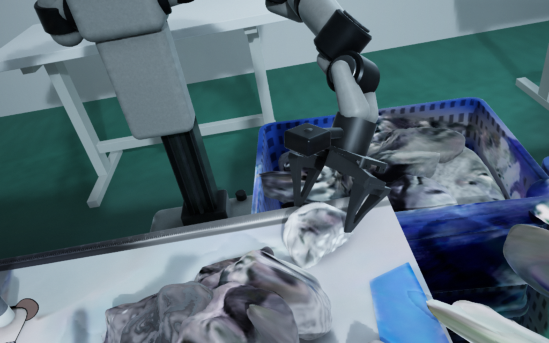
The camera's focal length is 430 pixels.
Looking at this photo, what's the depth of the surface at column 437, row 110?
roughly 111.8 cm
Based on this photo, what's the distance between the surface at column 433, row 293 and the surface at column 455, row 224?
roughly 20.1 cm
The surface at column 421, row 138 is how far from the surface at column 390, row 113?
roughly 14.5 cm
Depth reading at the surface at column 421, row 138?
roughly 100.8 cm
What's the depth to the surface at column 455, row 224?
roughly 81.9 cm
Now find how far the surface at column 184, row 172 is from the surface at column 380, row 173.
roughly 69.9 cm
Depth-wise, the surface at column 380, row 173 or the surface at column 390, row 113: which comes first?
the surface at column 380, row 173
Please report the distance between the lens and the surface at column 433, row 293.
roughly 93.2 cm
